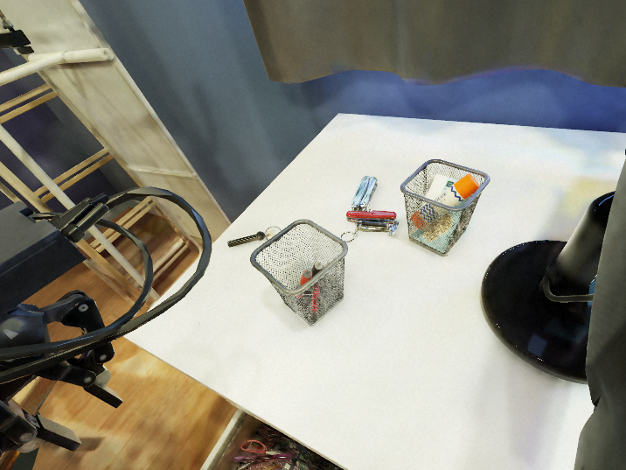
(1) From the point at (179, 262), how far is the upright mesh bin seen at (462, 230)?
Solution: around 1.552 meters
(2) From the point at (195, 466), how far is the point at (617, 408)?
Solution: around 1.194 meters
(3) From the point at (407, 58), how far is the point at (120, 150)?
Solution: around 1.138 meters
(4) From the point at (587, 286), how far is the point at (358, 300)?
Solution: around 0.267 meters
